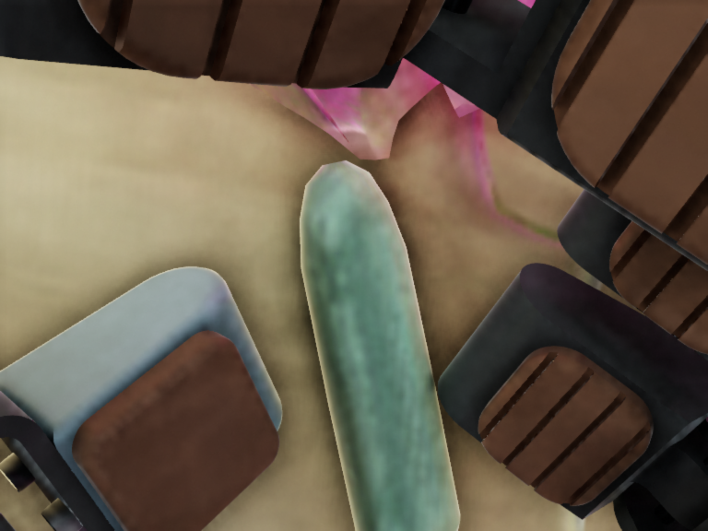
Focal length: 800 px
Q1. What's nearer the camera in this picture, point (475,283) or point (597,323)?
A1. point (597,323)

Q2. What distance is there between point (597,323) and point (475,283)?
A2. 1.0 inches

Q3. What distance is point (223,318) from the camera at?
A3. 3.3 inches

Q4. Quick check: how far is point (343,243) from point (501,165)?
A4. 1.2 inches

Q5. In three-dimensional space, how far apart are point (223,318) and point (247,97)?
A5. 1.3 inches

Q6. Could you estimate how far point (343,243) is from the camera?
A6. 3.7 inches

Q7. Point (247,97) — depth?
A7. 4.1 inches

